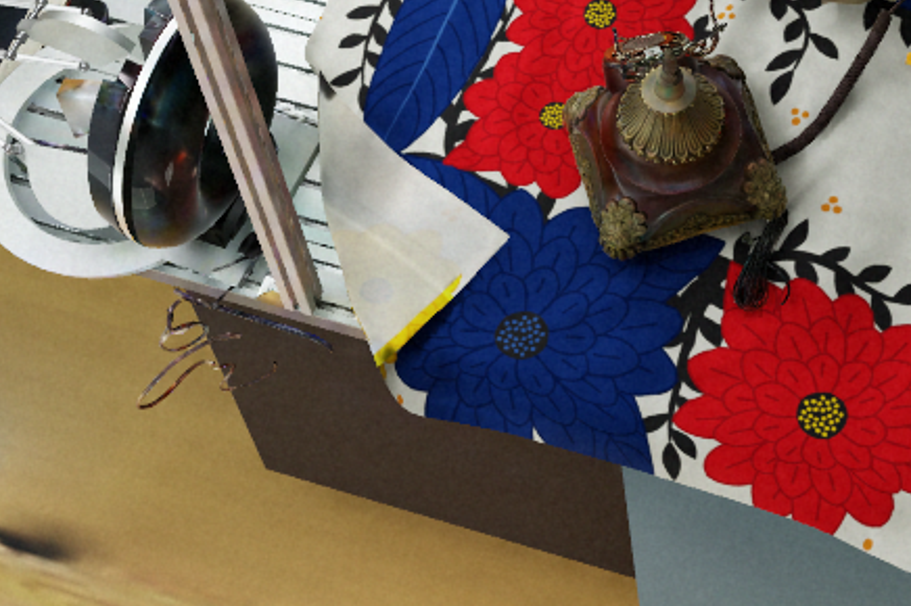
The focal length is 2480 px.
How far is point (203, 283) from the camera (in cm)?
239.8
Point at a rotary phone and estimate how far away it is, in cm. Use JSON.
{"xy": [640, 141], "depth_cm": 232.7}
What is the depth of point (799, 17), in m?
2.520
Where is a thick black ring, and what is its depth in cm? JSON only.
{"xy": [138, 136], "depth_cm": 221.0}
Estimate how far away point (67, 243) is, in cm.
241.4
